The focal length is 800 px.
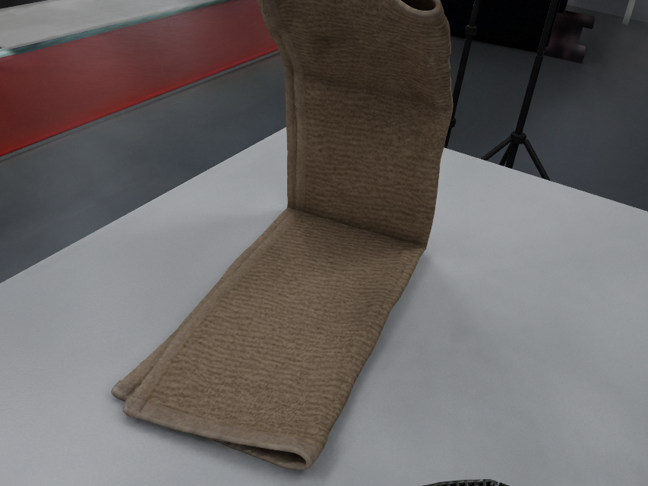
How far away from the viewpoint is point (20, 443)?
0.56m

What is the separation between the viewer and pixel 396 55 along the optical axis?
68.9cm

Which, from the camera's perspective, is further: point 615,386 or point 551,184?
point 551,184

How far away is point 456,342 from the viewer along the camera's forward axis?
2.509ft

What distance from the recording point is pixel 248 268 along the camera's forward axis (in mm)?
808

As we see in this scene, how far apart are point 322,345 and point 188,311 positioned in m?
0.13

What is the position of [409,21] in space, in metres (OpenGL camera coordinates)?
(0.064, 0.167, -0.607)

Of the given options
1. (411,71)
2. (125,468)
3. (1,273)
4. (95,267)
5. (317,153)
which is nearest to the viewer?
(125,468)

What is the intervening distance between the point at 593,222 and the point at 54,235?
1.74 m

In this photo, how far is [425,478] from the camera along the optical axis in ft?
1.97

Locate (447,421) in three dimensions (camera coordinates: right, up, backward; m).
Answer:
(0.101, -0.146, -0.661)

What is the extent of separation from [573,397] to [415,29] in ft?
1.16

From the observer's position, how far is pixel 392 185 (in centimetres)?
85.6

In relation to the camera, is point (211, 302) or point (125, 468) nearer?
point (125, 468)

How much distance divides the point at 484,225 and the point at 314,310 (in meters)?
0.33

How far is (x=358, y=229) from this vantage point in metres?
0.92

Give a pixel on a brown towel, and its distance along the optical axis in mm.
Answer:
(367, 174), 861 mm

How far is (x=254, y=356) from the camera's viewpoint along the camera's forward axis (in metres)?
0.68
